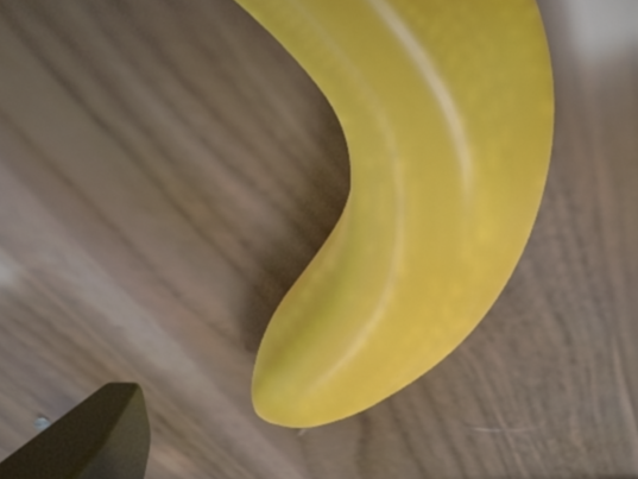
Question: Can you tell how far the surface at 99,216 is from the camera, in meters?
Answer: Looking through the camera, the surface at 99,216 is about 0.194 m away.

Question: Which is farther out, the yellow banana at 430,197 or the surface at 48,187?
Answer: Of the two, the yellow banana at 430,197 and the surface at 48,187, the farther is the surface at 48,187.

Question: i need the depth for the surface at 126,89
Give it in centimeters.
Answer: The distance between the lens and the surface at 126,89 is 16.6 cm.

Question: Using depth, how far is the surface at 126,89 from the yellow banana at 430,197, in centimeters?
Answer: distance from the surface at 126,89 to the yellow banana at 430,197 is roughly 6.3 cm

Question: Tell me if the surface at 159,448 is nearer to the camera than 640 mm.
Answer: yes

